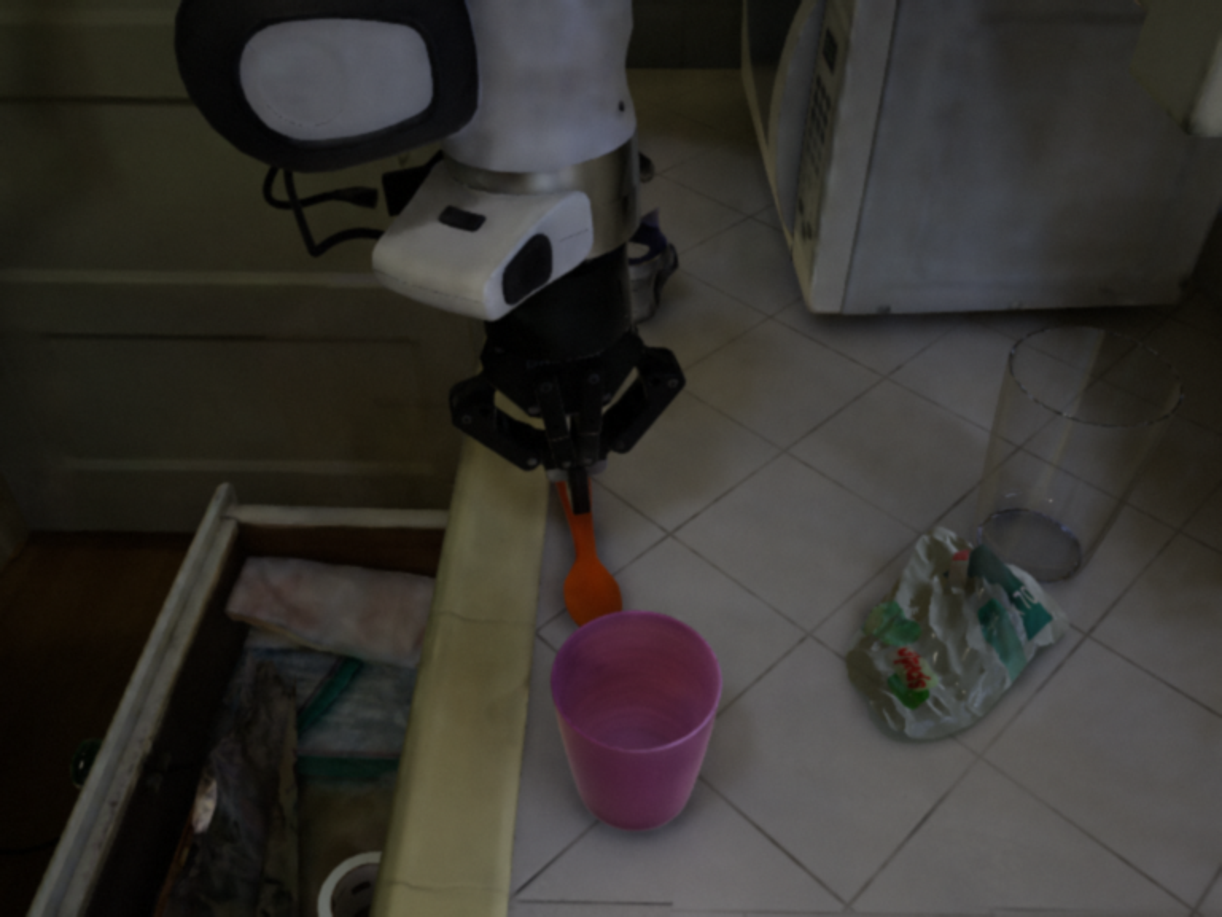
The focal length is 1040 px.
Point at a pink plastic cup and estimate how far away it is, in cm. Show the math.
Pixel: (630, 712)
Endpoints: (601, 821), (653, 612)
Apparent size = √((653 − 601)² + (821 − 612)²) = 215 px
Real size ≈ 10.0 cm
Depth = focal length × real size / apparent size = 1040 × 10.0 / 215 = 48.4 cm
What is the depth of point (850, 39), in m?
0.651
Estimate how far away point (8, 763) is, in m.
1.533
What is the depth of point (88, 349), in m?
1.626
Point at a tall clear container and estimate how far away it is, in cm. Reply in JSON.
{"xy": [1054, 394], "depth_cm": 59.6}
